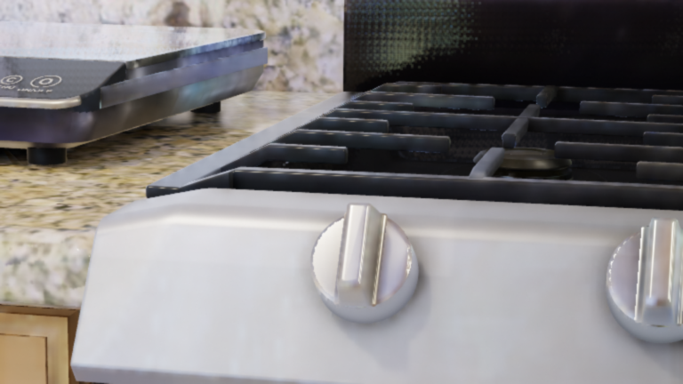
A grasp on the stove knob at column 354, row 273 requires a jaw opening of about 5 centimeters.
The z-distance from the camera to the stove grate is 95 centimeters.
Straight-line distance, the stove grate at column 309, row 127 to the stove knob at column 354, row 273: 30 centimeters.
